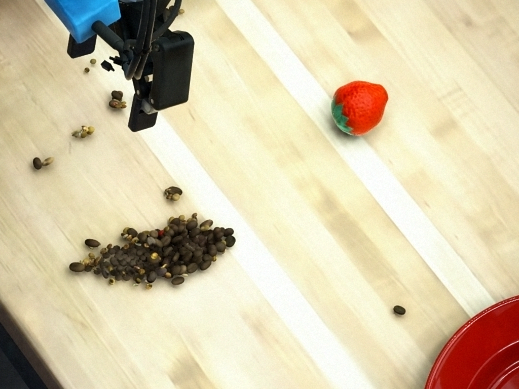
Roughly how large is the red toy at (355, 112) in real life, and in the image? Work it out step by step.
True size ≈ 4.6 cm
Opposite edges: (348, 134), (365, 81)
Size in the image = √((365 − 348)² + (134 − 81)²) = 56 px
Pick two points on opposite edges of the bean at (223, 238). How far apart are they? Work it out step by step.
True size ≈ 2.1 cm
Opposite edges: (213, 229), (232, 246)
Size in the image = √((232 − 213)² + (246 − 229)²) = 25 px
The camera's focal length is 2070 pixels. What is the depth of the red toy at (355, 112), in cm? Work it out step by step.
Distance from the camera = focal length × true size ÷ size in the image = 2070 × 4.6 ÷ 56 = 170.0 cm
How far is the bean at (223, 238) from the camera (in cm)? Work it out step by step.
Distance from the camera = focal length × true size ÷ size in the image = 2070 × 2.1 ÷ 25 = 173.9 cm
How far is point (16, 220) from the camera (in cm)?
166.9
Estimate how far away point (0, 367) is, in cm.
262.7
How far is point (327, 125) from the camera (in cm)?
175.1
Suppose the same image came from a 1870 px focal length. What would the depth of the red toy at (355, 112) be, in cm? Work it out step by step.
Distance from the camera = focal length × true size ÷ size in the image = 1870 × 4.6 ÷ 56 = 153.6 cm
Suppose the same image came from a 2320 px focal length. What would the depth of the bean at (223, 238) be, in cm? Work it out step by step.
Distance from the camera = focal length × true size ÷ size in the image = 2320 × 2.1 ÷ 25 = 194.9 cm
